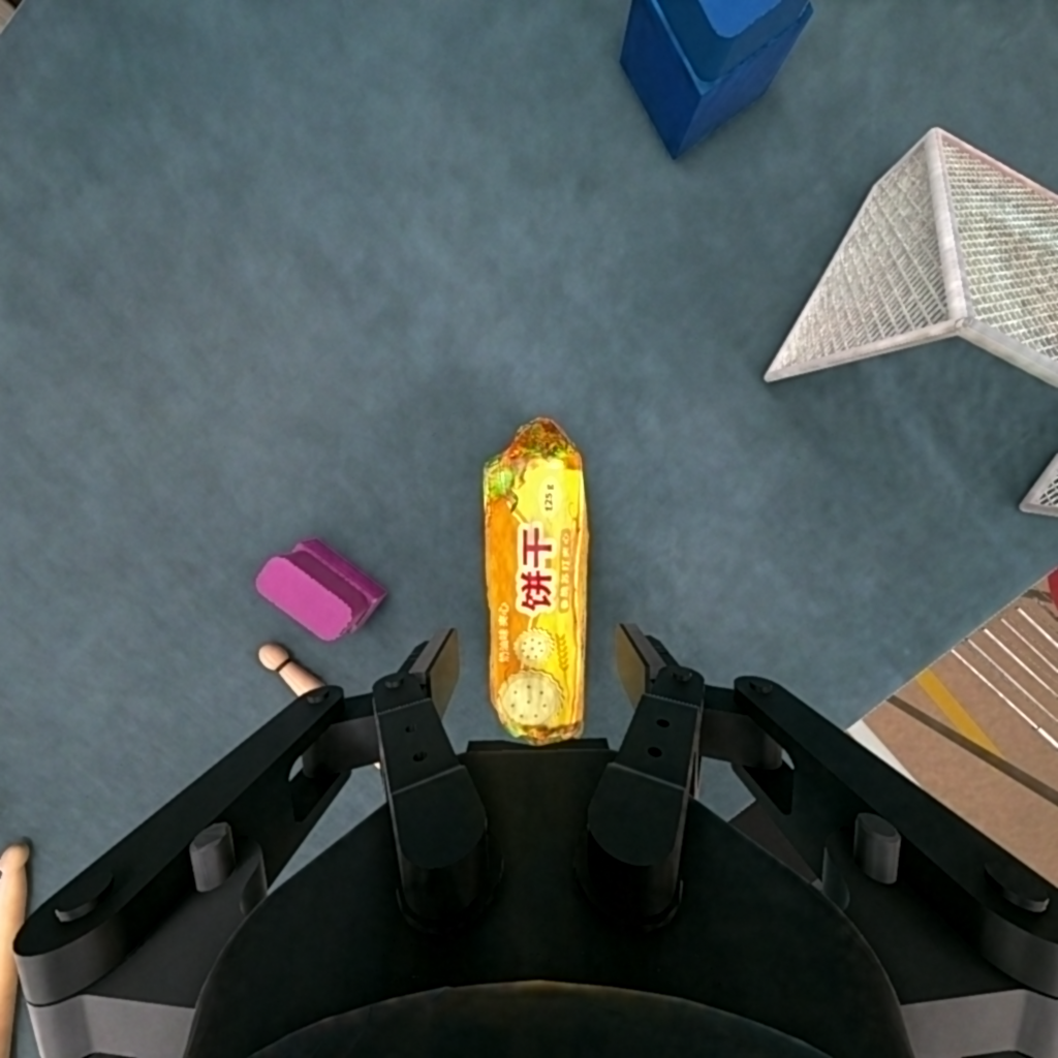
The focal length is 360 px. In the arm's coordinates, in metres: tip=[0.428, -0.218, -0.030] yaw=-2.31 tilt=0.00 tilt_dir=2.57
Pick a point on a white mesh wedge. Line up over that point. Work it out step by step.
White mesh wedge: at (1016, 276)
Spot straight below the gripper: (536, 605)
Offset right in the picture ≈ 0.202 m
Offset up in the picture ≈ 0.145 m
Picture right, in the arm's axes = (cos(yaw), sin(yaw)) = (cos(-2.31), sin(-2.31)) = (-0.674, -0.739)
Picture up, in the arm's axes = (-sin(yaw), cos(yaw)) = (0.739, -0.674)
Move = offset right × picture right + offset up × picture up = 0.202 × (-0.674, -0.739) + 0.145 × (0.739, -0.674) = (-0.029, -0.247) m
Target = tip + move = (0.428, -0.218) + (-0.029, -0.247) = (0.399, -0.465) m
Length of the move = √((-0.029)² + (-0.247)²) = 0.249 m
Lined up to begin with (within 0.02 m)? 0.249 ≥ 0.02, so no
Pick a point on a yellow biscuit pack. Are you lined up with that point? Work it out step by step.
Yellow biscuit pack: at (530, 561)
Spot straight below the gripper: (536, 605)
Offset right in the picture ≈ -0.003 m
Offset up in the picture ≈ 0.024 m
Picture right, in the arm's axes = (cos(yaw), sin(yaw)) = (cos(-2.31), sin(-2.31)) = (-0.674, -0.739)
Picture up, in the arm's axes = (-sin(yaw), cos(yaw)) = (0.739, -0.674)
Move = offset right × picture right + offset up × picture up = -0.003 × (-0.674, -0.739) + 0.024 × (0.739, -0.674) = (0.020, -0.014) m
Target = tip + move = (0.428, -0.218) + (0.020, -0.014) = (0.448, -0.232) m
Length of the move = √(0.020² + (-0.014)²) = 0.024 m
Lined up (within 0.02 m)? 0.024 ≥ 0.02, so no
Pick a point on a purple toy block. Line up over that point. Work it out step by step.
Purple toy block: at (312, 573)
Spot straight below the gripper: (536, 605)
Offset right in the picture ≈ -0.134 m
Offset up in the picture ≈ 0.015 m
Picture right, in the arm's axes = (cos(yaw), sin(yaw)) = (cos(-2.31), sin(-2.31)) = (-0.674, -0.739)
Picture up, in the arm's axes = (-sin(yaw), cos(yaw)) = (0.739, -0.674)
Move = offset right × picture right + offset up × picture up = -0.134 × (-0.674, -0.739) + 0.015 × (0.739, -0.674) = (0.101, 0.089) m
Target = tip + move = (0.428, -0.218) + (0.101, 0.089) = (0.529, -0.129) m
Length of the move = √(0.101² + 0.089²) = 0.135 m
Lined up to begin with (within 0.02 m)? 0.135 ≥ 0.02, so no
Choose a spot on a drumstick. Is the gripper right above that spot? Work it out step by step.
Drumstick: at (273, 659)
Spot straight below the gripper: (536, 605)
Offset right in the picture ≈ -0.184 m
Offset up in the picture ≈ -0.050 m
Picture right, in the arm's axes = (cos(yaw), sin(yaw)) = (cos(-2.31), sin(-2.31)) = (-0.674, -0.739)
Picture up, in the arm's axes = (-sin(yaw), cos(yaw)) = (0.739, -0.674)
Move = offset right × picture right + offset up × picture up = -0.184 × (-0.674, -0.739) + (-0.050) × (0.739, -0.674) = (0.087, 0.170) m
Target = tip + move = (0.428, -0.218) + (0.087, 0.170) = (0.515, -0.048) m
Length of the move = √(0.087² + 0.170²) = 0.191 m
Lined up (within 0.02 m)? 0.191 ≥ 0.02, so no
